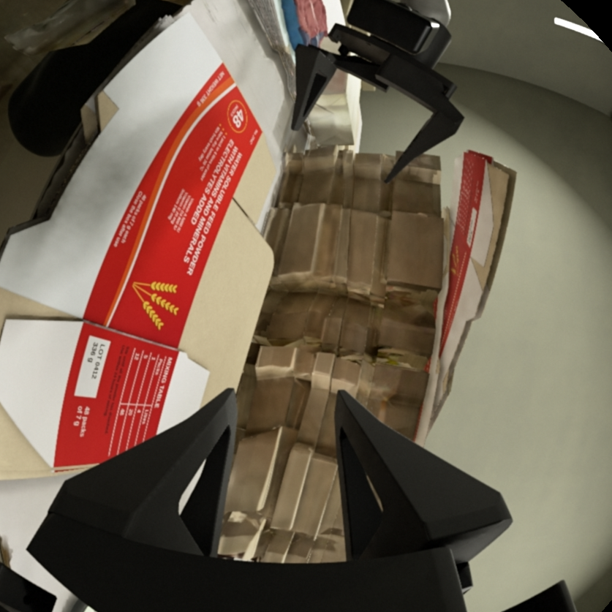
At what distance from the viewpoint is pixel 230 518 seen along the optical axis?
0.324 metres

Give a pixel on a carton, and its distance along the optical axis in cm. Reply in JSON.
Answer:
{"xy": [69, 381], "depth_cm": 12.3}

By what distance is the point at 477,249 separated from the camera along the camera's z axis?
22.2 cm

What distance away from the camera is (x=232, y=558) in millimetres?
327

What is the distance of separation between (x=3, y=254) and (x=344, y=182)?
43.1 cm

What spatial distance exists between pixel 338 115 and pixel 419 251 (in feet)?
0.901

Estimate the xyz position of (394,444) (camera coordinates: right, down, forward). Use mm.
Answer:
(22, 32, 63)

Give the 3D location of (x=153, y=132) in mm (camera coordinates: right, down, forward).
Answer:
(-94, -113, 150)

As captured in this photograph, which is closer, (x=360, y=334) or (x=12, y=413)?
(x=12, y=413)

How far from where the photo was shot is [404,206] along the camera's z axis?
15.81 inches

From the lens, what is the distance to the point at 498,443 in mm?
1165

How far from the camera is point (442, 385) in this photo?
0.277 metres

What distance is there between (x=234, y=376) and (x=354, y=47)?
0.345 meters

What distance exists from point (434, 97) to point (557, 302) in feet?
5.696

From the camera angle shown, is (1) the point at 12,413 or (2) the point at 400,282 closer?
(1) the point at 12,413

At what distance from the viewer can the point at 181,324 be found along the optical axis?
0.706ft

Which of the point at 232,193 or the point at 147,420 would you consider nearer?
the point at 147,420

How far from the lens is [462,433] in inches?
48.30
